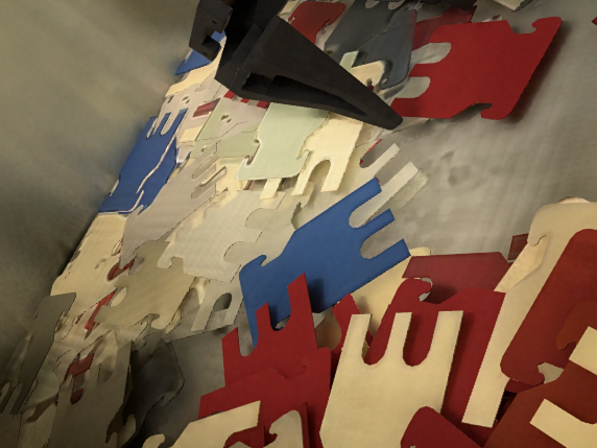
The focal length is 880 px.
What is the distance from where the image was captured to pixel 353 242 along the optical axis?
38.6 cm

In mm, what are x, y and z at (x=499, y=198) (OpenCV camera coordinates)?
(80, -10, 352)

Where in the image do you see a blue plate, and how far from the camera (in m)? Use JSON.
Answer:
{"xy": [334, 237], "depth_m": 0.395}

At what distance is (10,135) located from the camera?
567mm

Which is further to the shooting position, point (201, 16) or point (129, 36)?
point (129, 36)

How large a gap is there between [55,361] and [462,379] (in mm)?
309

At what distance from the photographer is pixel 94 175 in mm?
605

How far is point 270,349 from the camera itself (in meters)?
0.37

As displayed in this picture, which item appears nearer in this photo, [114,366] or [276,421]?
[276,421]

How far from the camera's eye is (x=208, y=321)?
42.4 cm

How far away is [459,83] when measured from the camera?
0.40 metres

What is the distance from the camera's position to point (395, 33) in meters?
0.46

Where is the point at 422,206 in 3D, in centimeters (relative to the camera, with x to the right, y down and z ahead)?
(5.4, -0.8, 38.4)

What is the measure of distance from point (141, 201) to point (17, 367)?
0.420 ft

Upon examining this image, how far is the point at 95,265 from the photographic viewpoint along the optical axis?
550 millimetres

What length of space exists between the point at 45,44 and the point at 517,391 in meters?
0.43

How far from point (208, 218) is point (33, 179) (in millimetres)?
158

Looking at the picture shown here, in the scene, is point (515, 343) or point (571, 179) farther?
point (571, 179)

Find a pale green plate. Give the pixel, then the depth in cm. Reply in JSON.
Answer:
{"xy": [288, 122], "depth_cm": 47.1}
